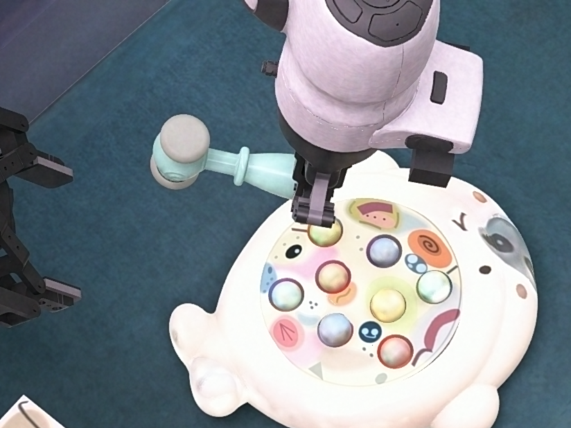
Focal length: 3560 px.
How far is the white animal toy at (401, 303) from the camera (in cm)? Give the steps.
Physical size ≈ 22.0 cm
Edges: (230, 270), (534, 330)
Size in pixels = √((534 − 230)² + (330 − 270)²) = 310 px
Distance = focal length × physical size / size in pixels = 3560 × 22.0 / 310 = 252.6 cm
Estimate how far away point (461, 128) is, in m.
2.259
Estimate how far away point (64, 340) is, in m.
2.564
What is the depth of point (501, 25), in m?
2.630
